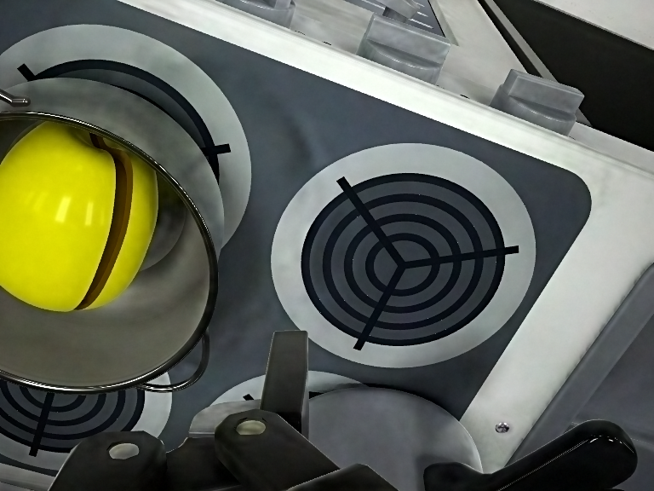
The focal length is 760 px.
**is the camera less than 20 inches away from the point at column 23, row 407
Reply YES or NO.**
YES

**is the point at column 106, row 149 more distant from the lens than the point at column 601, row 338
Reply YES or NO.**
NO

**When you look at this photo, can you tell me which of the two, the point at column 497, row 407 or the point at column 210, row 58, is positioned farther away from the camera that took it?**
The point at column 497, row 407, I'd say.

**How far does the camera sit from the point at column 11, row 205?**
The camera is 10.4 inches from the point at column 11, row 205.

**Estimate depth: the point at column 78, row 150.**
10.3 inches.

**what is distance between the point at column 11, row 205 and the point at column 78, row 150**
I'd say 1.2 inches.

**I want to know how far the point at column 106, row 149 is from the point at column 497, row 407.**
The distance is about 9.0 inches.

